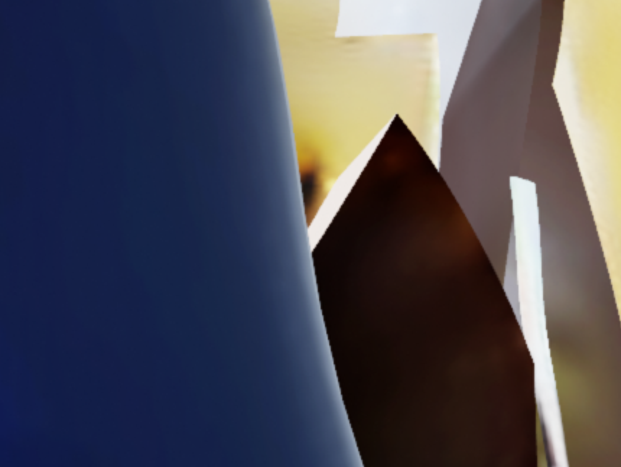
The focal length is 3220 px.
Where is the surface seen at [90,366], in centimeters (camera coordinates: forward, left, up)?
(60.8, 4.2, -2.5)

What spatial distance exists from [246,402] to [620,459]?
0.594 ft

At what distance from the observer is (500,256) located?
798 millimetres

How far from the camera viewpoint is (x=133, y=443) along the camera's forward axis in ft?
1.975

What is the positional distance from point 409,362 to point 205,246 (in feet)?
0.465

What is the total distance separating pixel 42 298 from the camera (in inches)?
24.12

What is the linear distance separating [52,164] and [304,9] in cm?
25.0

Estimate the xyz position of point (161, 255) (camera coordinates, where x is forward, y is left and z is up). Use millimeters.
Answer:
(631, 29, -4)

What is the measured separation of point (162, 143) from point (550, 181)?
0.176 m

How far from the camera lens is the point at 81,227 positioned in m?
0.625

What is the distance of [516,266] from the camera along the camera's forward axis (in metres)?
0.791

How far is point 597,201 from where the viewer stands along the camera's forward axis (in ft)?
2.506

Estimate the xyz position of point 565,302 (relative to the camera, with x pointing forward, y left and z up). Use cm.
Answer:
(79.1, -6.2, -1.7)

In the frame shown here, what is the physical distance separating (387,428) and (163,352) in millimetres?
162

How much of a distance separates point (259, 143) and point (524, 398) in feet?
0.392

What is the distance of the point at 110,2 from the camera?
660 mm

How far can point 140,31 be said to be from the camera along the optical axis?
66.0 cm

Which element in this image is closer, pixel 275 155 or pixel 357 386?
pixel 275 155

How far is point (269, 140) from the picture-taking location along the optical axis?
2.234ft
